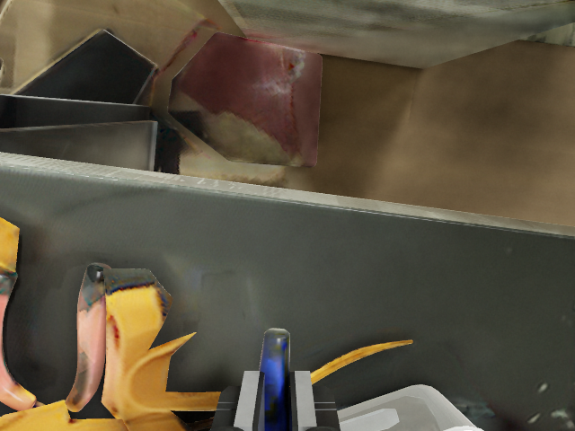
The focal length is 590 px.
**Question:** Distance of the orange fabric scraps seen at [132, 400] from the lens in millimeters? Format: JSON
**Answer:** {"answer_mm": 279}

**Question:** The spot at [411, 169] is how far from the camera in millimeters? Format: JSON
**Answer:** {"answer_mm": 1050}

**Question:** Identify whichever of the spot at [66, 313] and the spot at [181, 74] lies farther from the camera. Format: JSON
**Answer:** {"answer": "spot at [181, 74]"}

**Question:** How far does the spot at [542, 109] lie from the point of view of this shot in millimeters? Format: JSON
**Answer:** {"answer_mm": 1027}

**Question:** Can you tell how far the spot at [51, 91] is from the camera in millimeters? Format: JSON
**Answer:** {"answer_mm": 1015}

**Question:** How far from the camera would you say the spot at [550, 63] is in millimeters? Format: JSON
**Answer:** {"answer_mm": 1014}

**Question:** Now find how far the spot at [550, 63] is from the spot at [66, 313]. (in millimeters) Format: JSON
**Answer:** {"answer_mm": 965}

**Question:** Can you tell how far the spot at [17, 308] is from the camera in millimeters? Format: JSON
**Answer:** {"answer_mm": 290}

